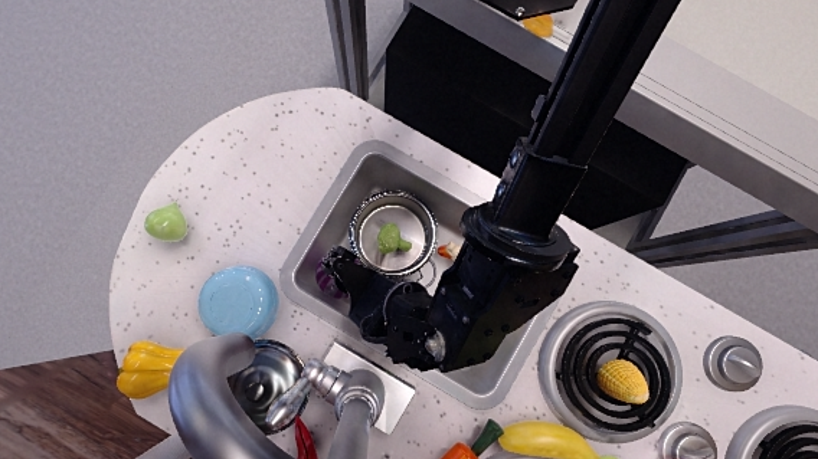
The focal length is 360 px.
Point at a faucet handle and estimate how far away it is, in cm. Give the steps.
Position in the image: (287, 407)
Edges: (272, 430), (329, 365)
Size in pixels = sqrt((329 - 272)^2 + (430 - 365)^2) = 86 px
Real size: about 6.8 cm
Depth = focal length * real size / size in pixels = 360 * 6.8 / 86 = 28.5 cm
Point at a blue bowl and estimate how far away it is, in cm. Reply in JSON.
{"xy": [232, 289], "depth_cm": 33.7}
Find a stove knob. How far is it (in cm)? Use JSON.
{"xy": [745, 361], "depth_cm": 33.7}
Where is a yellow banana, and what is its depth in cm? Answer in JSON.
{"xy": [529, 430], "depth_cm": 32.9}
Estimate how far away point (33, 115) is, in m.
0.948
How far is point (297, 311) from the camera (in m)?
0.362
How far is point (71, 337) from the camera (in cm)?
91.0
